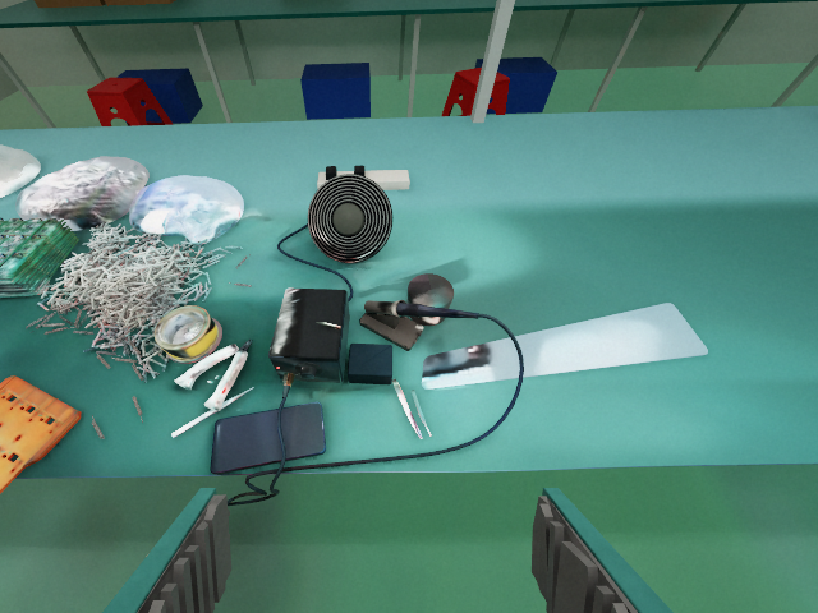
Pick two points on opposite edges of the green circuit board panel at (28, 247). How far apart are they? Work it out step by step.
True span ~ 17.4 cm
Opposite edges: (2, 274), (57, 219)
Apparent span = sqrt((57 - 2)**2 + (274 - 219)**2) = 78 px
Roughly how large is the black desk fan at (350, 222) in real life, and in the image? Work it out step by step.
True span ~ 18.5 cm
Opposite edges: (350, 173), (350, 262)
Apparent span = 262 - 173 = 89 px
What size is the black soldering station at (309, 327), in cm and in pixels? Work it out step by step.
True span ~ 16.0 cm
Opposite edges: (304, 381), (314, 288)
Apparent span = sqrt((314 - 304)**2 + (381 - 288)**2) = 94 px
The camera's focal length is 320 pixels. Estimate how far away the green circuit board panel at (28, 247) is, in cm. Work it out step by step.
Depth = focal length * true span / apparent span = 320 * 17.4 / 78 = 71.4 cm
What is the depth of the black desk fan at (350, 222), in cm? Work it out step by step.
Depth = focal length * true span / apparent span = 320 * 18.5 / 89 = 66.5 cm
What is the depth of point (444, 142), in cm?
107.7
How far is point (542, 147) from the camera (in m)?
1.041
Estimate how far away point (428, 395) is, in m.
0.543
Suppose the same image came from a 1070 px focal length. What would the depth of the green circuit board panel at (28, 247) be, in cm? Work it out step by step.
Depth = focal length * true span / apparent span = 1070 * 17.4 / 78 = 238.7 cm
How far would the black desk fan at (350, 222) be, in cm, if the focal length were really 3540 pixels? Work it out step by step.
Depth = focal length * true span / apparent span = 3540 * 18.5 / 89 = 735.8 cm
